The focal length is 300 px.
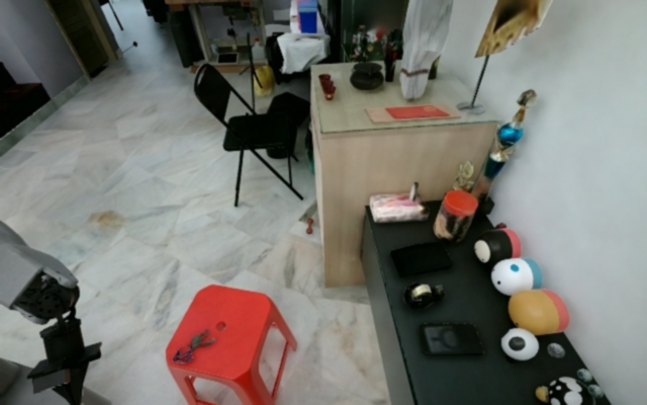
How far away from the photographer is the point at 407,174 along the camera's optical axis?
108.2 cm

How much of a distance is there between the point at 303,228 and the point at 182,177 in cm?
107.1

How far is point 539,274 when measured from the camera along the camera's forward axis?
82.0 centimetres

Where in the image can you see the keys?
(196,340)

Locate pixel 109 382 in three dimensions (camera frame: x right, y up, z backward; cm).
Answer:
(-89.9, -75.5, -126.0)

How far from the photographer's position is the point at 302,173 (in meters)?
2.256

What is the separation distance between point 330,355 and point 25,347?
1.390 meters

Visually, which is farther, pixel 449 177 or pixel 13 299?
pixel 449 177

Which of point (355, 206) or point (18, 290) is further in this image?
point (355, 206)

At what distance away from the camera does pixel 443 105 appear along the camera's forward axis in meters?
1.031

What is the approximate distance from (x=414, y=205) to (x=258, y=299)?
2.128 feet

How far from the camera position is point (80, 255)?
174.1cm

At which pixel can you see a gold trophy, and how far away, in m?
(463, 178), 1.011 m

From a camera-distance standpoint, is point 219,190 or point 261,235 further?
point 219,190

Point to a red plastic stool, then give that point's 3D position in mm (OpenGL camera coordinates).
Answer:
(246, 310), at (-261, -363, -1009)

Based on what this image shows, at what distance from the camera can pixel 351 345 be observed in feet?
4.421

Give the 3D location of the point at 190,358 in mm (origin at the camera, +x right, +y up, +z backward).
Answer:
(-396, -465, -892)

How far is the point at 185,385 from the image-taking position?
98.4 centimetres

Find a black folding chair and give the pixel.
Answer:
(266, 125)

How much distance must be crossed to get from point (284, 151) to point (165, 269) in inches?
46.43

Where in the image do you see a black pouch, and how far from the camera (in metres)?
[435,259], 0.958 metres

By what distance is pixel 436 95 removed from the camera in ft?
3.614
